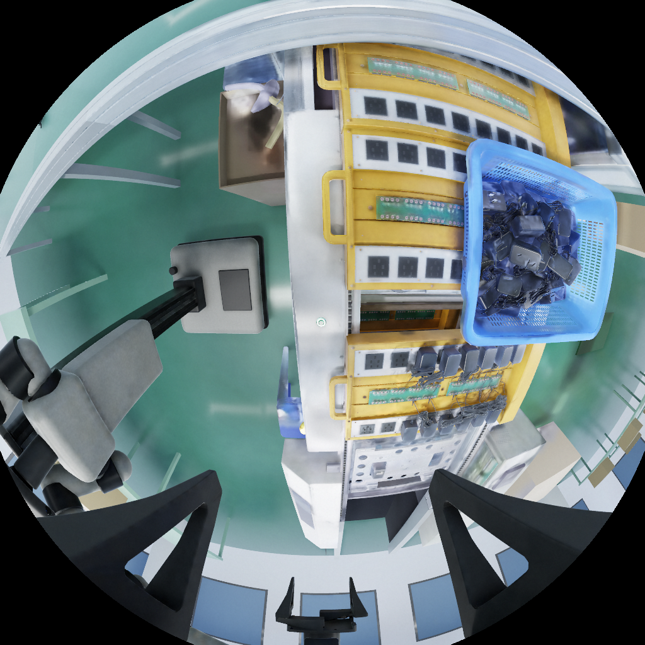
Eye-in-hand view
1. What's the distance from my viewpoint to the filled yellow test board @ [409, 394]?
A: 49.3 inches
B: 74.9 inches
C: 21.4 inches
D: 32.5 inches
C
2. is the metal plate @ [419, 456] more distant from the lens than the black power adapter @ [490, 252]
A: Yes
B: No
A
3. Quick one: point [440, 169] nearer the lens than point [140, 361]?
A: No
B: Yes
B
